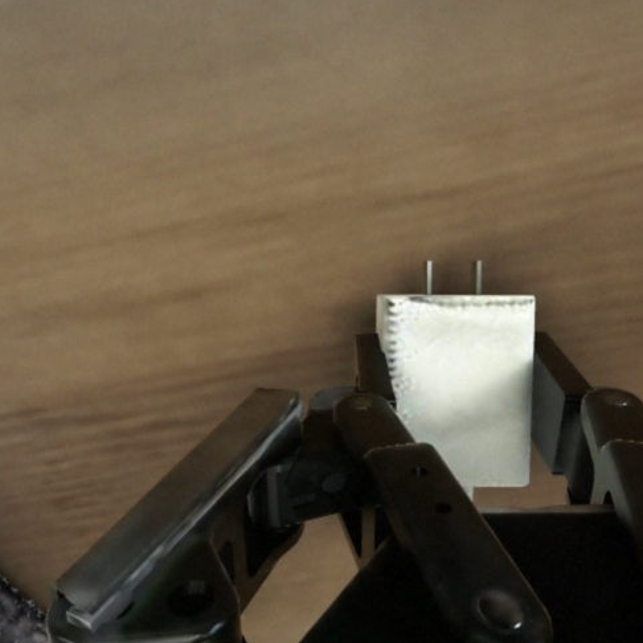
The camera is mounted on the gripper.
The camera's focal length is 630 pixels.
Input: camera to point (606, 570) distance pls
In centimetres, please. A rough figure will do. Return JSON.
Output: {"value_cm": 9}
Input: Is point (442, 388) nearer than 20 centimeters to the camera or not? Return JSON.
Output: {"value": true}
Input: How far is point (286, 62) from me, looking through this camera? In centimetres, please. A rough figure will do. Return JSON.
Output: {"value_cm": 16}
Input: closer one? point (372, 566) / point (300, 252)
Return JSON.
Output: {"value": "point (372, 566)"}
